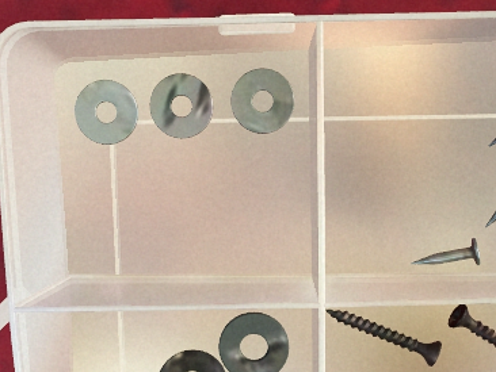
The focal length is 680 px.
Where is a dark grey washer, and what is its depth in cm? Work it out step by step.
Pixel: (273, 355)
Endpoints: (218, 346), (290, 346)
Size in pixels = 290 - 218 = 72 px
Physical size ≈ 1.7 cm
Distance from the camera = focal length × physical size / size in pixels = 680 × 1.7 / 72 = 16.1 cm
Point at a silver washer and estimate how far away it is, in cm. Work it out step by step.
Pixel: (86, 112)
Endpoints: (106, 79), (106, 144)
Size in pixels = 144 - 79 = 65 px
Physical size ≈ 1.4 cm
Distance from the camera = focal length × physical size / size in pixels = 680 × 1.4 / 65 = 14.6 cm
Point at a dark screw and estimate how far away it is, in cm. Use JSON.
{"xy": [476, 326], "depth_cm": 15.4}
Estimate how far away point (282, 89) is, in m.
0.149
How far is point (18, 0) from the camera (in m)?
0.150
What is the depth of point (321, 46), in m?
0.124
